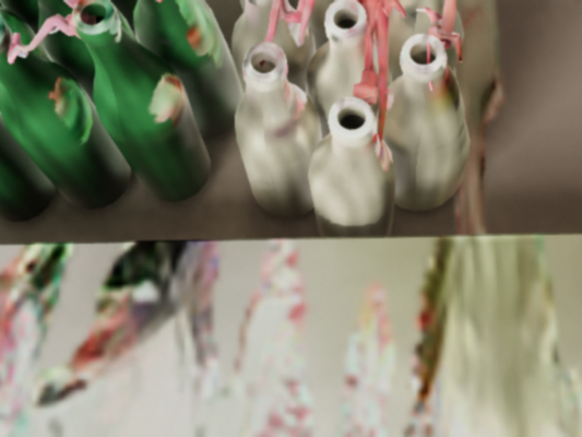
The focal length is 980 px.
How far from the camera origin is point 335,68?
2.245 feet

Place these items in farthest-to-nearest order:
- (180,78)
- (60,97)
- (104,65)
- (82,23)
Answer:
1. (180,78)
2. (60,97)
3. (104,65)
4. (82,23)

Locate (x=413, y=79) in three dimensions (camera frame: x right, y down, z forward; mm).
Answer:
(78, -89, 630)

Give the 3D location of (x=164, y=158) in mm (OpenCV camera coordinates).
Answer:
(-99, -47, 769)

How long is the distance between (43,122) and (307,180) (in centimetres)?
21.0

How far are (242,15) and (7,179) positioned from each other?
236 mm

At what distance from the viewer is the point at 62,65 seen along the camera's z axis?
733 millimetres

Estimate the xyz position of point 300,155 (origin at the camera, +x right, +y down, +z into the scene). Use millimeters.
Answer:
(7, -47, 730)

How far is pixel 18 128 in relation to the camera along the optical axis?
716 millimetres

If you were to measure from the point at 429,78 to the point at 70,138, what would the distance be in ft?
0.90

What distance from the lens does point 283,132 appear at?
2.303 ft

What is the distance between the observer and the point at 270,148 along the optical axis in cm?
71.3

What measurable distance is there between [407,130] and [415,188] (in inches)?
4.03

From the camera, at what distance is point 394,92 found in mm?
698

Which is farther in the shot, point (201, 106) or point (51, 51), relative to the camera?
point (201, 106)

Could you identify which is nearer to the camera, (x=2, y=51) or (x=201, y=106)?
(x=2, y=51)

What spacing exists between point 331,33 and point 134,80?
0.466 feet

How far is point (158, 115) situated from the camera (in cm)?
70.5

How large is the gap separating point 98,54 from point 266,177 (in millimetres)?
177

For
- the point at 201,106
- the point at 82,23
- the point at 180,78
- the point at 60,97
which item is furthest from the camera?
the point at 201,106

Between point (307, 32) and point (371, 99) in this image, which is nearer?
point (371, 99)

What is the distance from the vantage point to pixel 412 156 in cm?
72.2

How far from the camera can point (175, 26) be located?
69.0 centimetres
